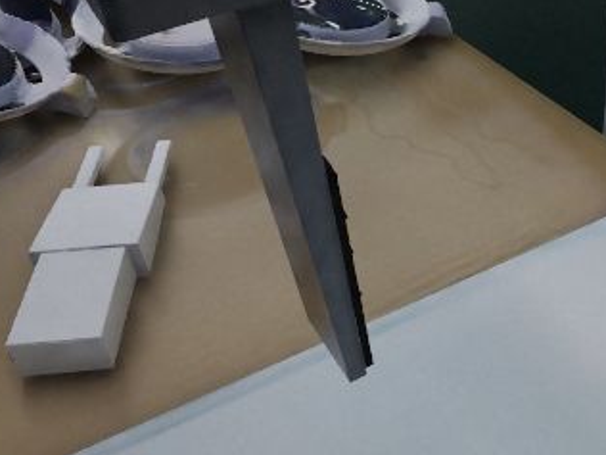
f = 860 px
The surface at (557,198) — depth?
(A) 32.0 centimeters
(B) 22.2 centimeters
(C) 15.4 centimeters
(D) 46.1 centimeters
D
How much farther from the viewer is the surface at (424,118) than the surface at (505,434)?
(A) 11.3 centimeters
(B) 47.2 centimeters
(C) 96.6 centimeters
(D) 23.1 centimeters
D
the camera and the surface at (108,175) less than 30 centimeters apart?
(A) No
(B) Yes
A
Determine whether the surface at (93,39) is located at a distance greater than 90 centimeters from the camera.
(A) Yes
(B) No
B
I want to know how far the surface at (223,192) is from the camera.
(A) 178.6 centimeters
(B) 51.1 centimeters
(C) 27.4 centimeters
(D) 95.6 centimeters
B
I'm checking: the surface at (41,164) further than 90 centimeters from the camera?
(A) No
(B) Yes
A
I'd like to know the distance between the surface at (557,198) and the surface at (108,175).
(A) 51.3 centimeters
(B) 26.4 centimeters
B
